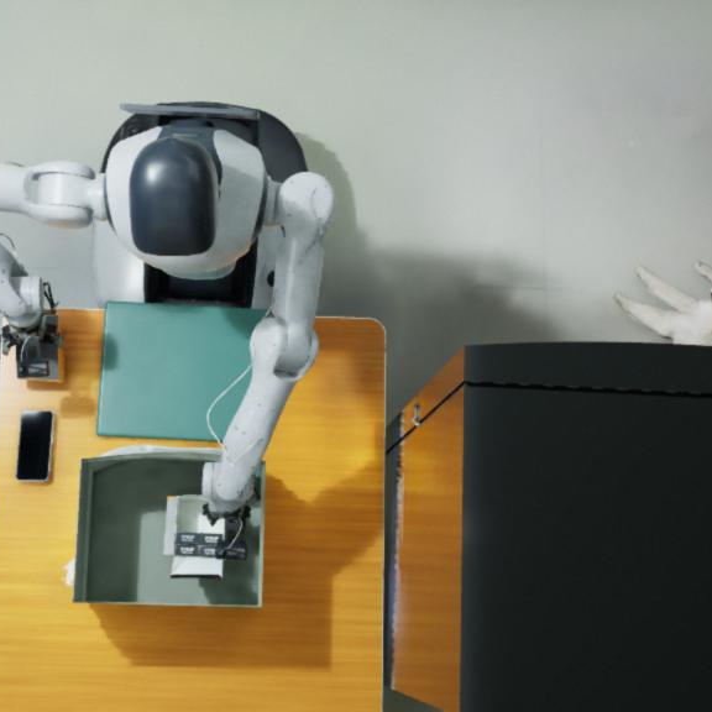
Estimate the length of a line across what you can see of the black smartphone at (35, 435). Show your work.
Physical span ≈ 16.7 cm
Endpoints: (31, 481), (38, 410)
Apparent span = √((38 − 31)² + (481 − 410)²) = 71 px
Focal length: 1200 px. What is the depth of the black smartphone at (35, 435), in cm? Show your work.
Distance = focal length × physical span / apparent span = 1200 × 16.7 / 71 = 282.3 cm
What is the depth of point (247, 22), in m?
3.854
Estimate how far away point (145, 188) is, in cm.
202.6
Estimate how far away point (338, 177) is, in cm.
377.2
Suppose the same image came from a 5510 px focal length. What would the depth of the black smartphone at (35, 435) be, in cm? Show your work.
Distance = focal length × physical span / apparent span = 5510 × 16.7 / 71 = 1296.0 cm
